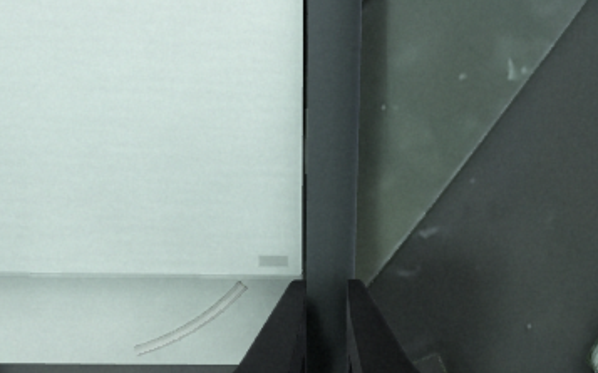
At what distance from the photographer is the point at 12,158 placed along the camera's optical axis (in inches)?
4.15

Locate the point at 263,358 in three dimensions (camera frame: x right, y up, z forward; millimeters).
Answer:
(-5, -25, 77)

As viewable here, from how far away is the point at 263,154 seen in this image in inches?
4.02

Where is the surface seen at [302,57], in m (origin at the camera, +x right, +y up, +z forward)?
(0.001, 0.025, 0.098)

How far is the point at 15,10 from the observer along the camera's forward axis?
0.325ft

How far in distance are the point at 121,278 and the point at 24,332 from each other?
0.086 ft

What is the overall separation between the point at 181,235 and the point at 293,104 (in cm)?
3.5

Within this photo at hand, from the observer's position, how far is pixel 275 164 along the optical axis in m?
0.102

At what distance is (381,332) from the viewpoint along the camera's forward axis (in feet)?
0.274

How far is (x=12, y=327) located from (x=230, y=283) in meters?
0.051

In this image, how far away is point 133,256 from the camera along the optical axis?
0.356 feet

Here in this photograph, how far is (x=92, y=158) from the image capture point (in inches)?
4.11

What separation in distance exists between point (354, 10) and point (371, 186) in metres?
0.092

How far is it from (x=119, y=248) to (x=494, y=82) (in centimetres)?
13.1

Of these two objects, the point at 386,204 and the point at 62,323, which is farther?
the point at 386,204

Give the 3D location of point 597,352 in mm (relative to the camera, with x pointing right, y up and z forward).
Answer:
(113, -62, 186)

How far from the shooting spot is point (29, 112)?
0.103 m

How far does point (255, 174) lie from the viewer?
0.103 m

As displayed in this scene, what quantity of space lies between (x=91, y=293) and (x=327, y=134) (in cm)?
6.5
